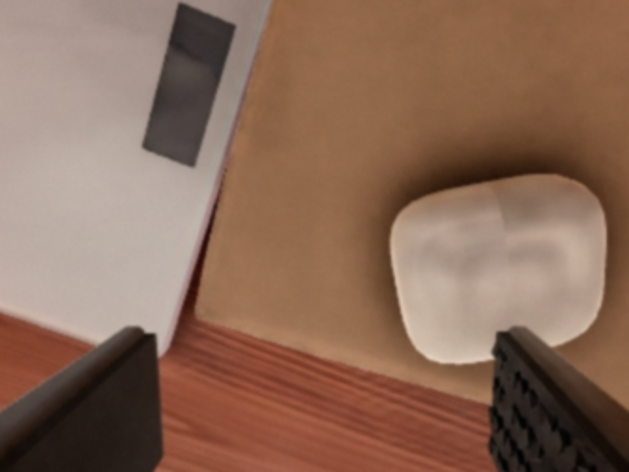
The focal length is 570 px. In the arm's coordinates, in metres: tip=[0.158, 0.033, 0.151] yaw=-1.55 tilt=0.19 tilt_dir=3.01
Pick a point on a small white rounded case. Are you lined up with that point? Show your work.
Small white rounded case: at (450, 259)
Where the gripper would land: (338, 282)
Error right in the image ~ 0.025 m
Error up in the image ~ 0.016 m
Image right, in the arm's axes = (cos(yaw), sin(yaw)) = (cos(-1.55), sin(-1.55)) = (0.021, -1.000)
Image up, in the arm's axes = (-sin(yaw), cos(yaw)) = (1.000, 0.021)
Move = error right * image right + error up * image up = 0.025 * (0.021, -1.000) + 0.016 * (1.000, 0.021) = (0.017, -0.025) m
Goal = tip + move = (0.158, 0.033) + (0.017, -0.025) = (0.175, 0.008) m
Length of the move = sqrt(0.017**2 + (-0.025)**2) = 0.030 m
Lined up (within 0.02 m)? 0.030 >= 0.02, so no
